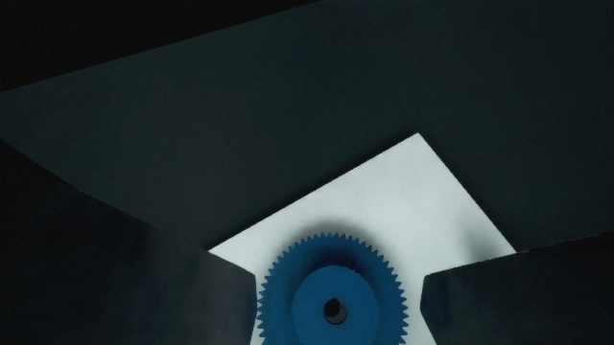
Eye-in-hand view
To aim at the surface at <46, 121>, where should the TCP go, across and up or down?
16.0 cm left, 3.3 cm up
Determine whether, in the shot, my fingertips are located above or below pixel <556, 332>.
above
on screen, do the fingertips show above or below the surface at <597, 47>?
below
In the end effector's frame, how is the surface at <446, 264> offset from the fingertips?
5.6 cm right, 2.6 cm down, 5.0 cm forward
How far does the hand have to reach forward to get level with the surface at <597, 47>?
approximately 14.3 cm
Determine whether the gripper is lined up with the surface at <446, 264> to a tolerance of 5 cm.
no
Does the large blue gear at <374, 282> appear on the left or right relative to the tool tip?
right
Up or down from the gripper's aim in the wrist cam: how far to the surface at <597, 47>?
7.7 cm up
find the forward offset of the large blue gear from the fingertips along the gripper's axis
approximately 3.6 cm
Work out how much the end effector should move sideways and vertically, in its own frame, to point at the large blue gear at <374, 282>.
2.0 cm right, 2.6 cm down
